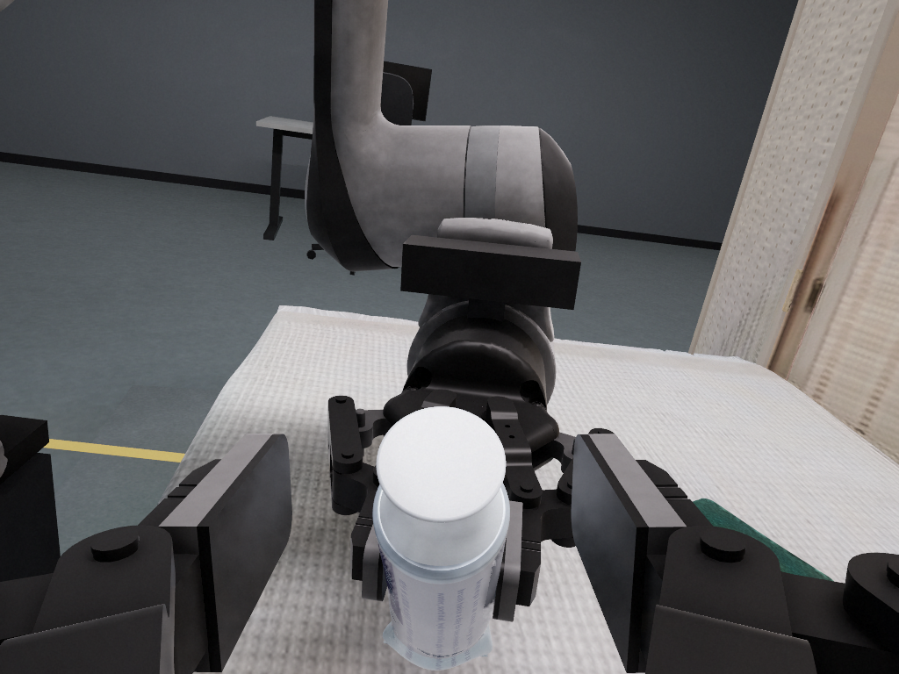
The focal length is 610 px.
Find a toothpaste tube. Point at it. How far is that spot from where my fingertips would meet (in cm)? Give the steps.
Where the fingertips would meet: at (430, 487), depth ≈ 11.5 cm
Toothpaste tube: at (441, 594), depth ≈ 15.9 cm
Forward = object depth − fingertip depth = 15.9 − 11.5 = 4.4 cm
Right of the fingertips ≈ 0.1 cm
Down from the fingertips ≈ 3.9 cm
Distance = √(forward² + right² + down²) = √(4.4² + 0.1² + 3.9²) = 5.9 cm
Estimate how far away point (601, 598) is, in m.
0.097
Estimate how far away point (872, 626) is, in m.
0.064
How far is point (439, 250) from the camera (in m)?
0.308
